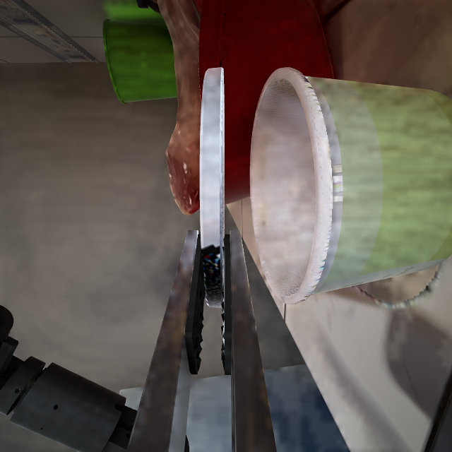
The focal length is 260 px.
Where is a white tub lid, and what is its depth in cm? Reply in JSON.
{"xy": [210, 152], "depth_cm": 9.1}
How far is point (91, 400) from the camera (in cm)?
35.6
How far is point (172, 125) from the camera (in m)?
1.262
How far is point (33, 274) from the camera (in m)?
1.415
